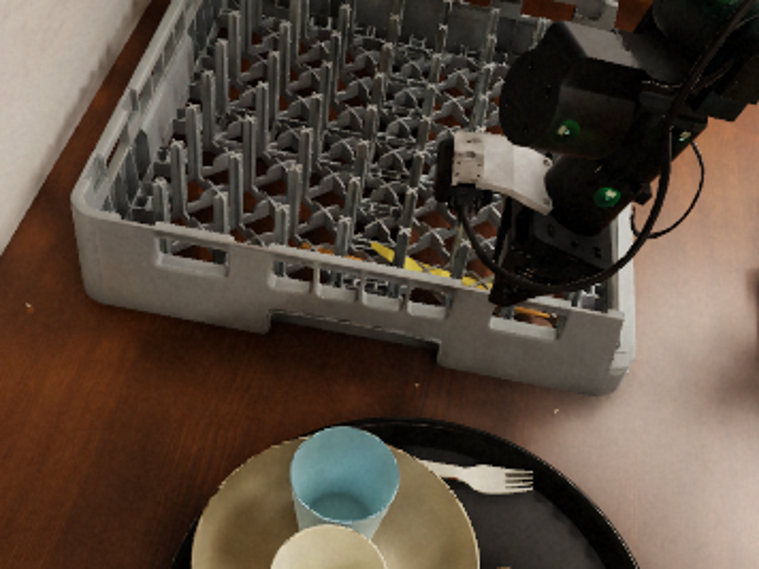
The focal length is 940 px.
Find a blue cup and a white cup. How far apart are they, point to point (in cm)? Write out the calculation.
Blue cup: at (337, 465), depth ≈ 70.9 cm
White cup: at (333, 567), depth ≈ 66.5 cm
Offset in the image plane ≈ 6.8 cm
Depth offset = 70.9 - 66.5 = 4.4 cm
Straight-line distance = √(offset in the image plane² + depth offset²) = √(6.8² + 4.4²) = 8.1 cm
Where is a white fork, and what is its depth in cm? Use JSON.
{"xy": [480, 480], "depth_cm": 77.1}
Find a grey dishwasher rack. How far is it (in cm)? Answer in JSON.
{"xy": [141, 256], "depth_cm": 77.9}
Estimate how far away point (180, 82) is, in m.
0.97
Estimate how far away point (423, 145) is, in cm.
92.3
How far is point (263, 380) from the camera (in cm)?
80.7
